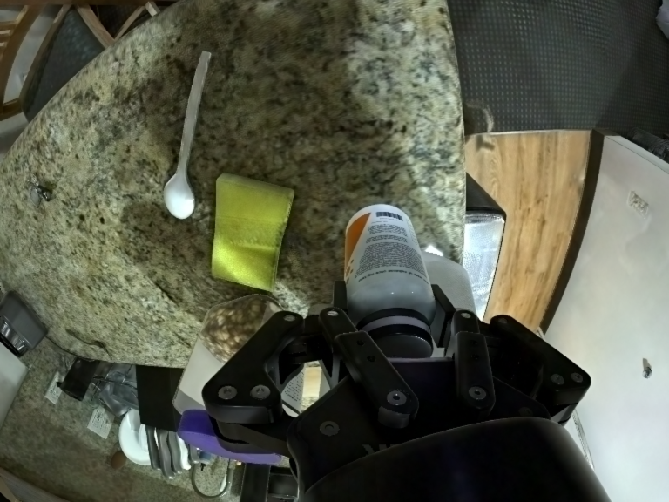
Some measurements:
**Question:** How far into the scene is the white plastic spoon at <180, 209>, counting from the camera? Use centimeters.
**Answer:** About 25.5 cm

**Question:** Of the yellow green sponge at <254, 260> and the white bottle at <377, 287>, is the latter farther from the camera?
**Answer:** No

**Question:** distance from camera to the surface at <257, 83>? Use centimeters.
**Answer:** About 19.5 cm

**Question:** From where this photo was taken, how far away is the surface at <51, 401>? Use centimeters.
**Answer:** About 53.6 cm

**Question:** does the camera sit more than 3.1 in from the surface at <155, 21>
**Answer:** Yes

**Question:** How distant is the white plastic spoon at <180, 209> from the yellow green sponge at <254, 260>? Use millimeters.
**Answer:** About 91 mm

